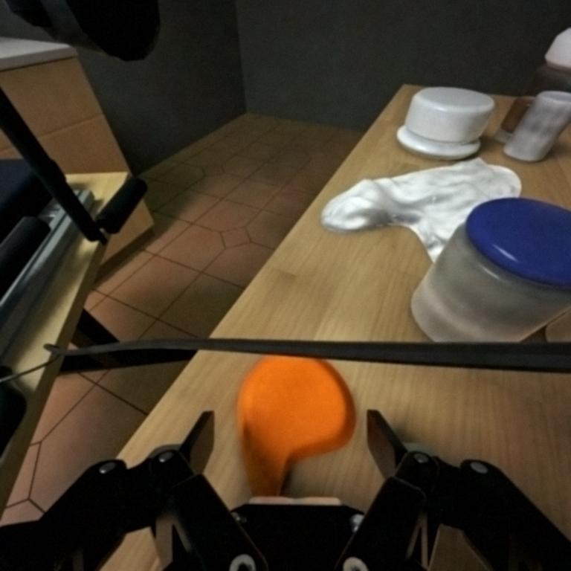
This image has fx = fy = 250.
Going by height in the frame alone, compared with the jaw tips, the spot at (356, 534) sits lower.
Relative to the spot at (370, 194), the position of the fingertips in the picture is lower.
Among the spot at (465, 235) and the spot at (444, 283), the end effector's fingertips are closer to the spot at (444, 283).
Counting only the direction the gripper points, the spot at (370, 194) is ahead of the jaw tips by 15.2 centimeters.
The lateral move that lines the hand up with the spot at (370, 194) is 10.1 centimeters right.
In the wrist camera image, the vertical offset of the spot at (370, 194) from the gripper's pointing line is 19.5 centimeters up.
